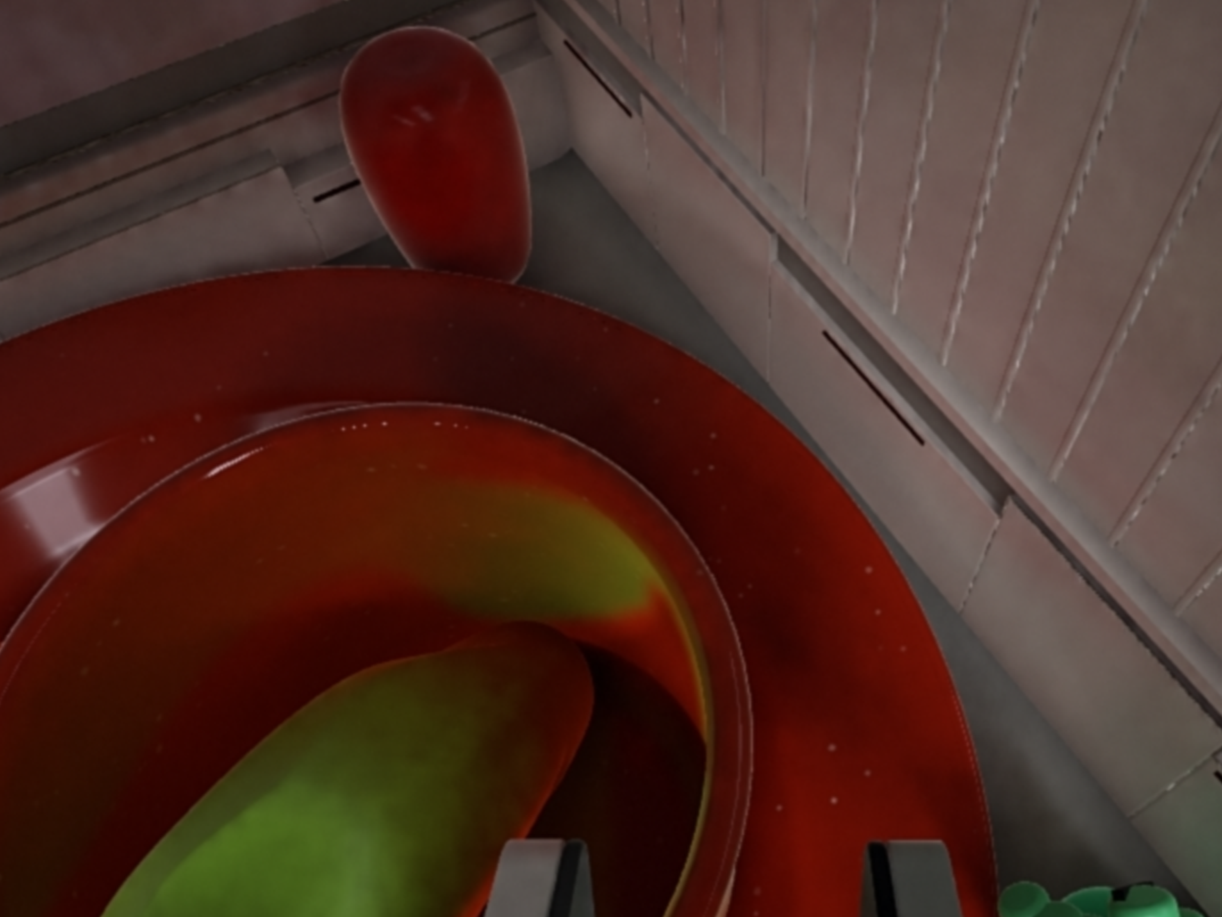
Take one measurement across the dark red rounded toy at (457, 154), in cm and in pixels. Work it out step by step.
Physical size ≈ 3.6 cm
Edges: (360, 181), (522, 137)
Size in pixels = sqrt((522 - 360)^2 + (181 - 137)^2) = 168 px
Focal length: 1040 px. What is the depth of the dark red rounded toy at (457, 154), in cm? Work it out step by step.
Depth = focal length * physical size / size in pixels = 1040 * 3.6 / 168 = 22.3 cm
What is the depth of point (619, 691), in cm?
19.8
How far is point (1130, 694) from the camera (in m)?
0.168
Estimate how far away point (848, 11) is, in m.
0.147
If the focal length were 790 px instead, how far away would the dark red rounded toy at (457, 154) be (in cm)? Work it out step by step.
Depth = focal length * physical size / size in pixels = 790 * 3.6 / 168 = 16.9 cm
